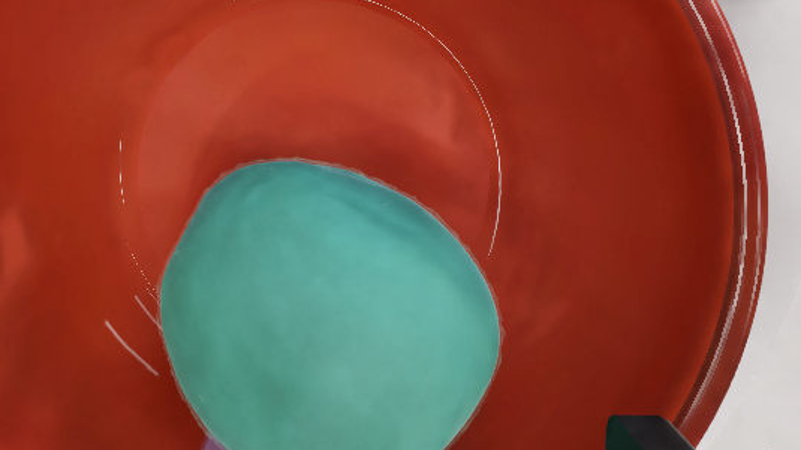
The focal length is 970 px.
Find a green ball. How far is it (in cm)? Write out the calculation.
Location: (337, 367)
Edge pixels: (176, 241), (474, 419)
Apparent size = √((474 - 176)² + (419 - 241)²) = 347 px
True size ≈ 6.3 cm
Distance = focal length · true size / apparent size = 970 · 6.3 / 347 = 17.6 cm
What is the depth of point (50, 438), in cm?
19.0
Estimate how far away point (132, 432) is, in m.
0.20
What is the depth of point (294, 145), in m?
0.22
